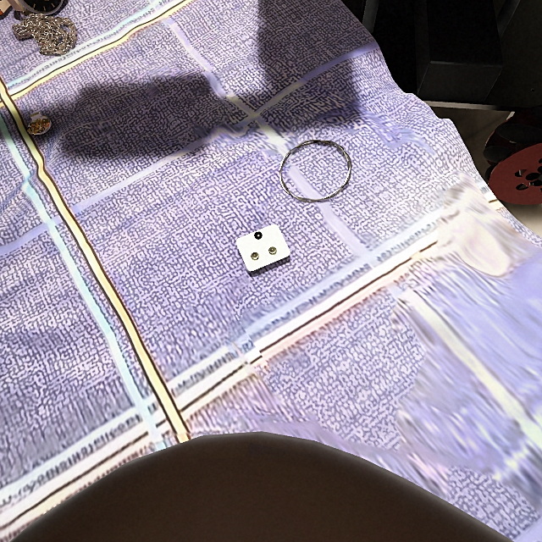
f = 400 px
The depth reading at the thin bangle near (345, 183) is 28.1 cm.
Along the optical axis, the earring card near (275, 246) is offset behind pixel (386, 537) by 17.7 cm.
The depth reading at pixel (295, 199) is 28.2 cm.
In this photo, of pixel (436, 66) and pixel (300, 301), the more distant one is pixel (436, 66).
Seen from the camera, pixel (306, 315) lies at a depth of 25.1 cm.
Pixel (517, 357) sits 23.1 cm from the camera.
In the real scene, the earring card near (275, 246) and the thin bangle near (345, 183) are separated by 6.9 cm, point to point.
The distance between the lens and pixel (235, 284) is 26.1 cm.
